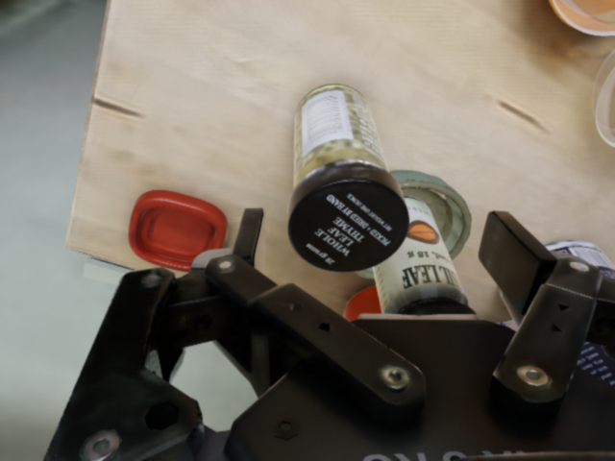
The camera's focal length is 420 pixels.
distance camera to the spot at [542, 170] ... 283 millimetres.
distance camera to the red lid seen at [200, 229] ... 303 millimetres.
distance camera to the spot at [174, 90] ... 241 millimetres.
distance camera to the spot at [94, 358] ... 84 millimetres.
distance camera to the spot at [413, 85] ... 243 millimetres.
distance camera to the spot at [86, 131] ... 256 millimetres.
